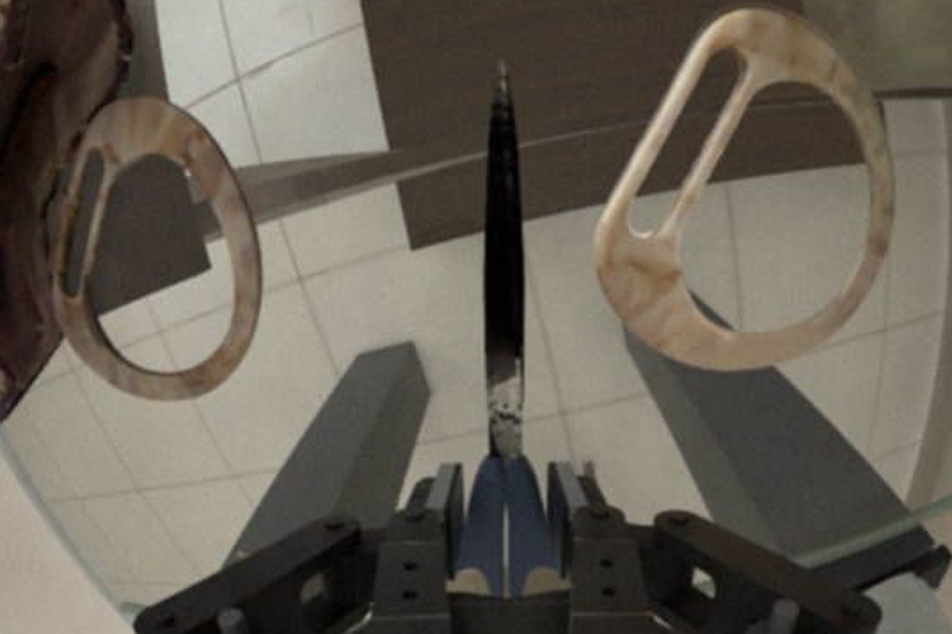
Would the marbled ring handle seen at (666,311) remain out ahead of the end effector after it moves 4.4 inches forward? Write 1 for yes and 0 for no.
0
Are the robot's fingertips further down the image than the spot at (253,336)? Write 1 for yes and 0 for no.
1
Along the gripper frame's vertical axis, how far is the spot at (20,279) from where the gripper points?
up 3.4 inches
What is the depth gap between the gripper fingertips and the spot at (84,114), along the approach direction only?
1.2 inches
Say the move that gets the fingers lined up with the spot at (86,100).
left 8.1 inches, then up 6.7 inches
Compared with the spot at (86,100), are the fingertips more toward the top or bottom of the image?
bottom
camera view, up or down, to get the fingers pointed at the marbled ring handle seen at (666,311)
up
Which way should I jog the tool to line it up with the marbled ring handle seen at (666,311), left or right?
right
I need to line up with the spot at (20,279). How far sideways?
left 11.3 inches
